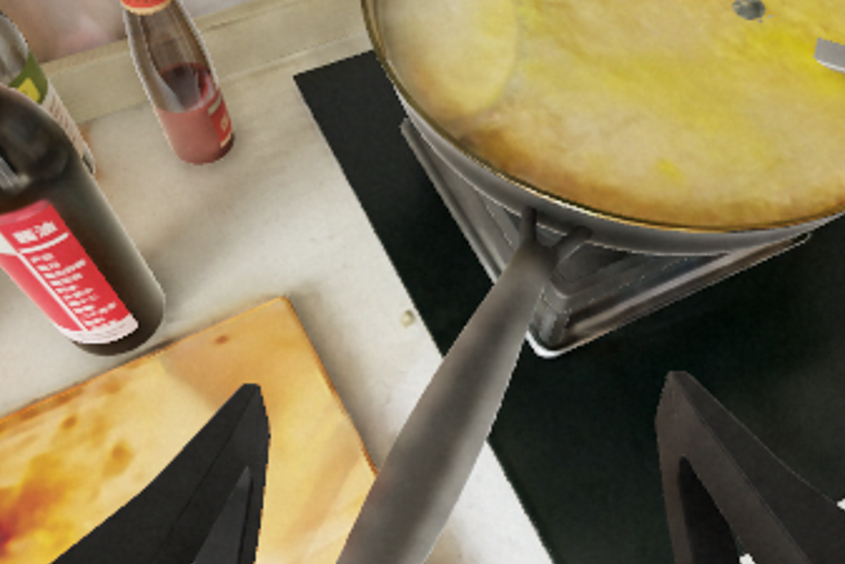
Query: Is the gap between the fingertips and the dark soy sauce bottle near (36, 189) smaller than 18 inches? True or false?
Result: true
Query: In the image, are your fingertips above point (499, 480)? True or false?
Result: true
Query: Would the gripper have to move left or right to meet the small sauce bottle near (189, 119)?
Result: left
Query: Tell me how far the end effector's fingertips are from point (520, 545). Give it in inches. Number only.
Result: 12.6
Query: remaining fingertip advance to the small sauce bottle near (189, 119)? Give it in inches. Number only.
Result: 14.8
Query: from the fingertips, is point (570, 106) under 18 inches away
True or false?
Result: true
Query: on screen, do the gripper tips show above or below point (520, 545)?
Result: above
